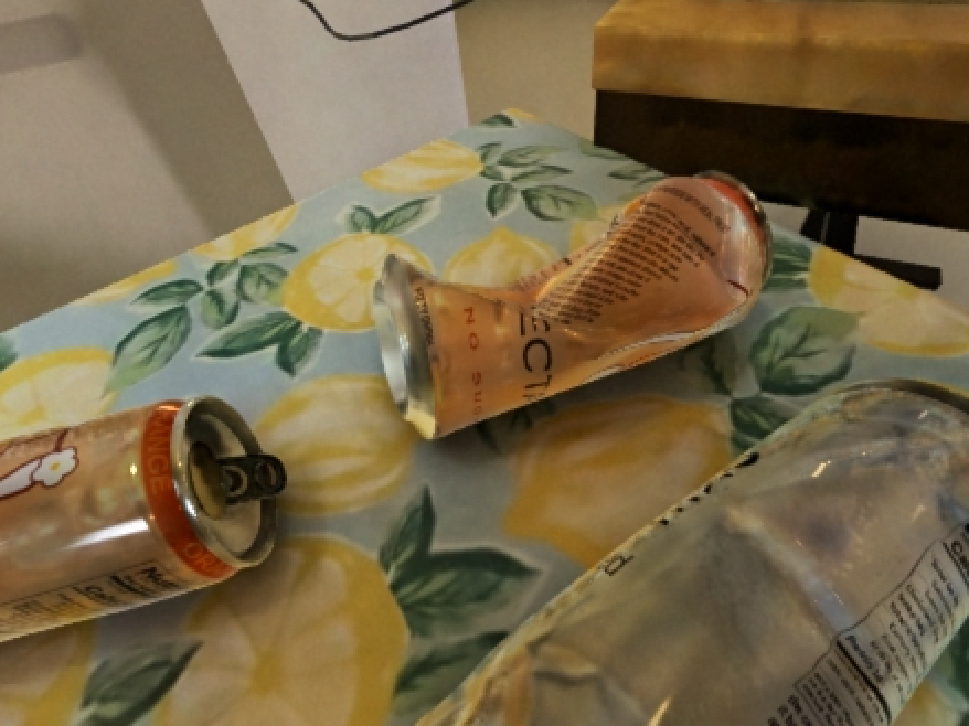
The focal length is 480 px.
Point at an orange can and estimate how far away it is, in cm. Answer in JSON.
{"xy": [696, 243], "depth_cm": 17.1}
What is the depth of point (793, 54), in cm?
23.6
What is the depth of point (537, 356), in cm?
14.7
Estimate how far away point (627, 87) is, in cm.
27.6
